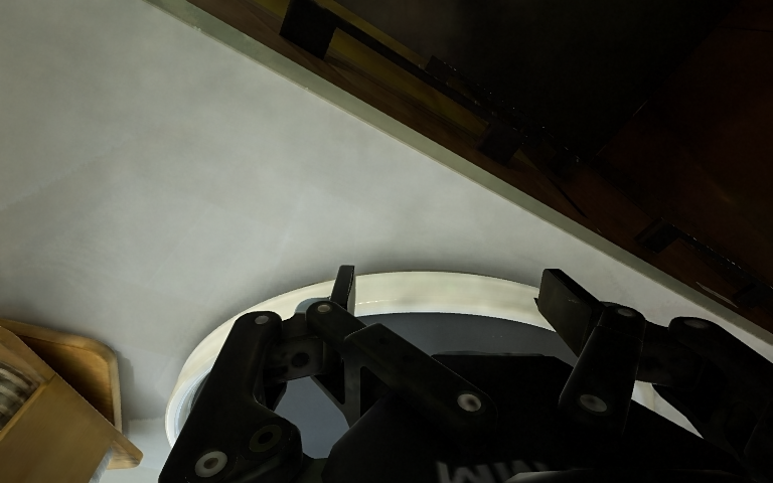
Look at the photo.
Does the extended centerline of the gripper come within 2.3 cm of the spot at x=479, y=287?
No.
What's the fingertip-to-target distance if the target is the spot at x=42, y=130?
Distance from the claw tips to the spot at x=42, y=130 is estimated at 22.9 cm.
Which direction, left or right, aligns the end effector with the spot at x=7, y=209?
The lateral correction needed for the spot at x=7, y=209 is to the left.
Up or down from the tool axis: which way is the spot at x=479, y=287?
To aim directly at the spot at x=479, y=287, the end effector must shift, in its own frame, down.
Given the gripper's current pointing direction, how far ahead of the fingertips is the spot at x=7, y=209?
Moving straight along its axis, the tool tip reaches the level of the spot at x=7, y=209 after 5.7 cm.
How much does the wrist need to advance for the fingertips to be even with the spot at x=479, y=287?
The axial distance from the jaws to the spot at x=479, y=287 is 4.5 cm.
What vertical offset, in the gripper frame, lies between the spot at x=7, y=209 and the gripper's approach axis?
Looking through the wrist camera, the vertical separation between the gripper's forward line and the spot at x=7, y=209 is 2.1 cm up.
